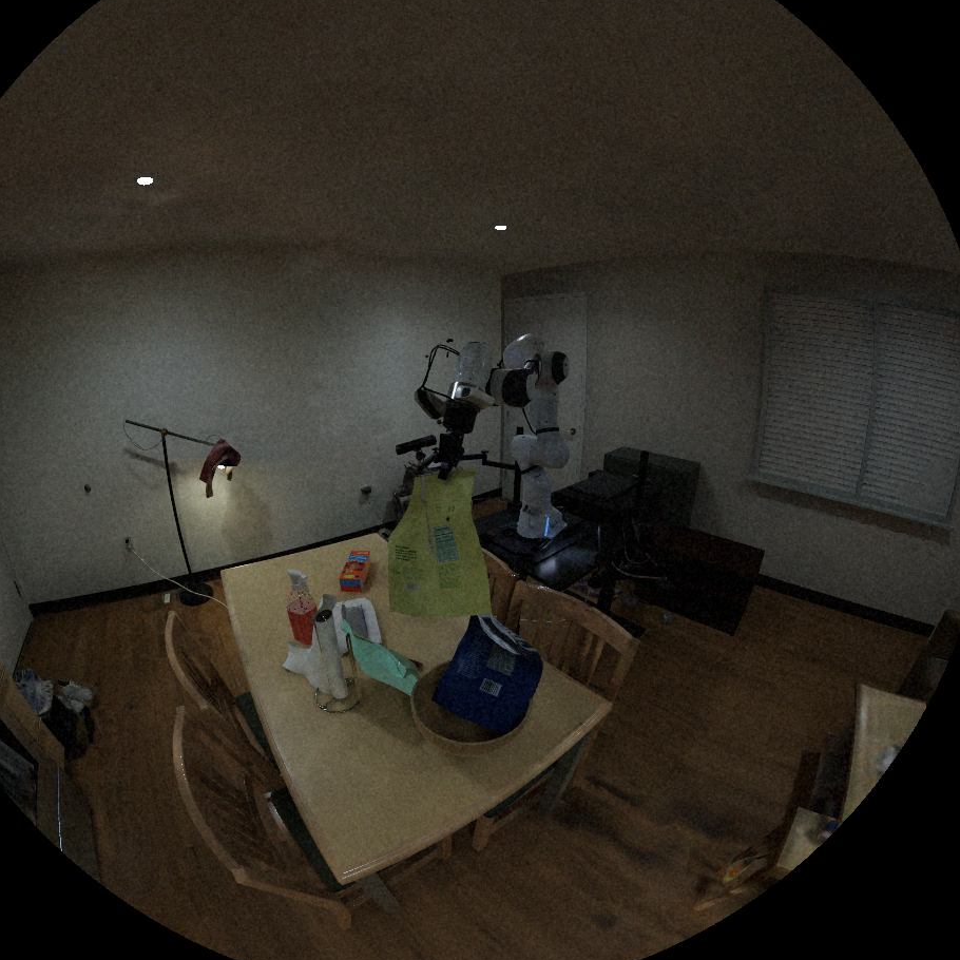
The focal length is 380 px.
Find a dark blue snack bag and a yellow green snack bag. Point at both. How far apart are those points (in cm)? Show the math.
Dark blue snack bag: pixel (490, 686), depth ≈ 71.9 cm
Yellow green snack bag: pixel (446, 567), depth ≈ 83.3 cm
Difference across the image ≈ 27.2 cm
Depth difference = 83.3 − 71.9 = 11.4 cm
Distance = √(difference across the image² + depth difference²) = √(27.2² + 11.4²) = 29.5 cm
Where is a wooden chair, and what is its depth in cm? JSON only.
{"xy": [187, 774], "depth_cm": 42.3}
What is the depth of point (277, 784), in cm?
74.4
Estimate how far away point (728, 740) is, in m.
1.010
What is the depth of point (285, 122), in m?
0.915
